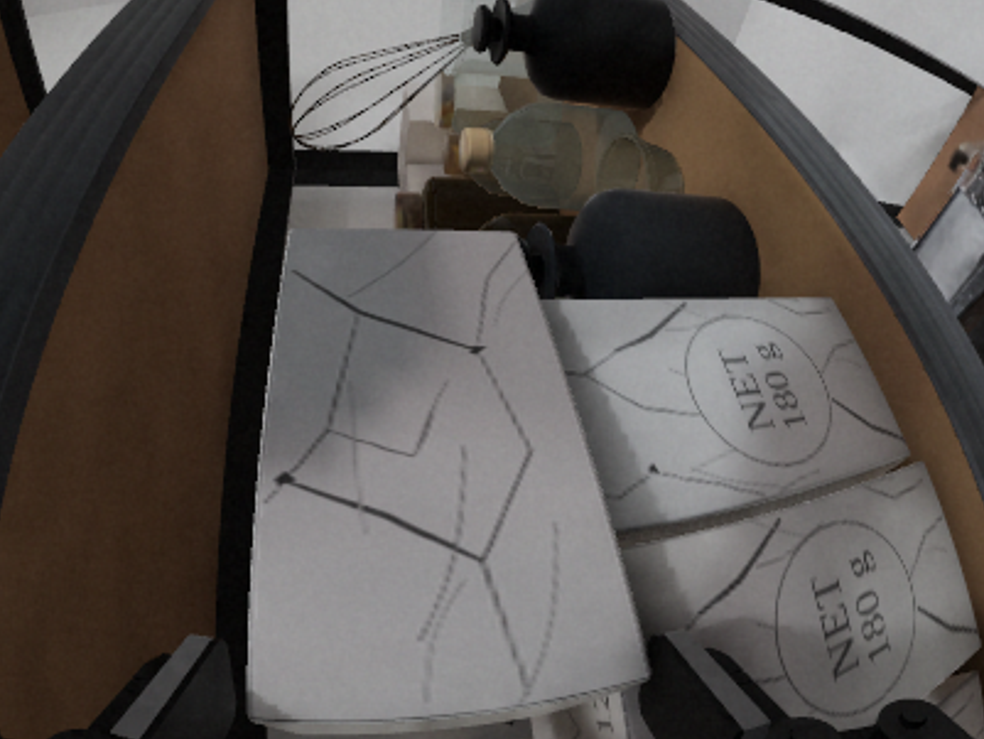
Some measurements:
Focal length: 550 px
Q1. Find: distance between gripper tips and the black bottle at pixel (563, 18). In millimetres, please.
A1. 320 millimetres

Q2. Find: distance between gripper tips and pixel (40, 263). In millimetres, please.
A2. 144 millimetres

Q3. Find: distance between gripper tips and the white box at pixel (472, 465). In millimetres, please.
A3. 47 millimetres

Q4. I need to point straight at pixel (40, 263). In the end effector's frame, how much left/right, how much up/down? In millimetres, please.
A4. left 110 millimetres, up 89 millimetres

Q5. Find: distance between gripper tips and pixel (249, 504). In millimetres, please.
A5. 436 millimetres

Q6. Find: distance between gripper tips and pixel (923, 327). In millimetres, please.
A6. 211 millimetres

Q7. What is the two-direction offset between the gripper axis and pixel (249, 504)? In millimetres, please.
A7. left 170 millimetres, down 94 millimetres

